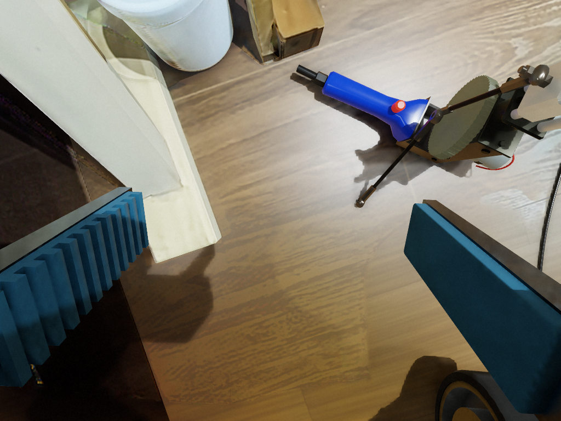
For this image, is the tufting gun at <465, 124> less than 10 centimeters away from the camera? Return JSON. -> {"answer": false}
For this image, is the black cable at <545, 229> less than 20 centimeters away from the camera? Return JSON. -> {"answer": false}
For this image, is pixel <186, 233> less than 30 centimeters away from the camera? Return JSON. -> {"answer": false}
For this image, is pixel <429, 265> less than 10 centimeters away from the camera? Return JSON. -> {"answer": true}
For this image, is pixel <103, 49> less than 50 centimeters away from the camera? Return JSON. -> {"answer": true}
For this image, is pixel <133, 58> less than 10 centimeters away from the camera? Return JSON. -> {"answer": false}
